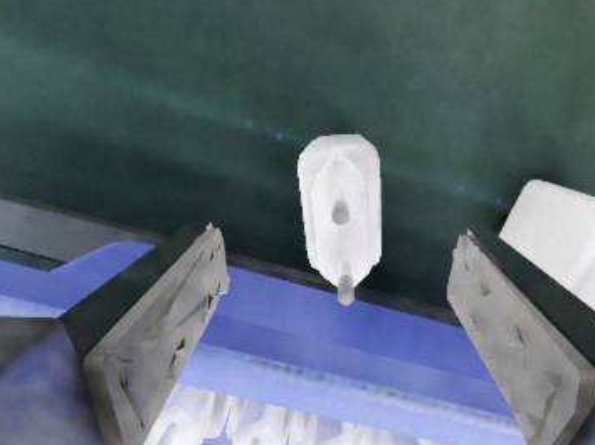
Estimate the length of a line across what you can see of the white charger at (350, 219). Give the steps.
Actual size ≈ 2.4 cm
Edge pixels: (304, 221), (381, 218)
Size in pixels = sqrt((381 - 304)^2 + (221 - 218)^2) = 77 px
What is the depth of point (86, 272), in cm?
12.8
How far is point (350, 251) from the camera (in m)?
0.090
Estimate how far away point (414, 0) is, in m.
0.126
